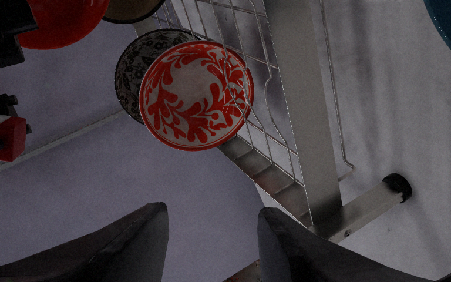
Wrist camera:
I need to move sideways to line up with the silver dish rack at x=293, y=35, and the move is 4 centimeters right.
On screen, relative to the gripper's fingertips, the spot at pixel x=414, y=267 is lower.
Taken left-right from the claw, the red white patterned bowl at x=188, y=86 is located 4 centimeters left.
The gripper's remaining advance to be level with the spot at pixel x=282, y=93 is 27 centimeters.
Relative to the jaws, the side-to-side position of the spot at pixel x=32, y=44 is 16 centimeters left.
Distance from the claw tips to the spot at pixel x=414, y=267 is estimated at 31 centimeters.
